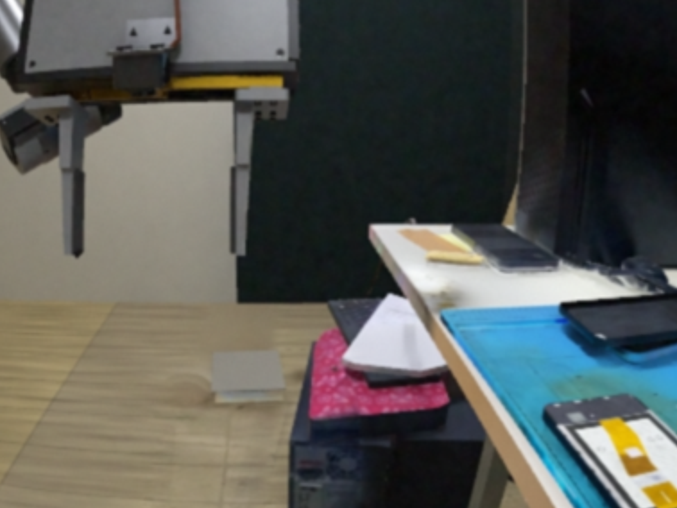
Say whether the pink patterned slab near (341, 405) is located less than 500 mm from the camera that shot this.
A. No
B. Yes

A

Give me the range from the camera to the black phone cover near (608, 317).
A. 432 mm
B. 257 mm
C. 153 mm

A

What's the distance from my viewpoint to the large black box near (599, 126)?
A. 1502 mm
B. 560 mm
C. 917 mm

B

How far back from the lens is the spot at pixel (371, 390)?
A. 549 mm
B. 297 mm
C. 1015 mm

C

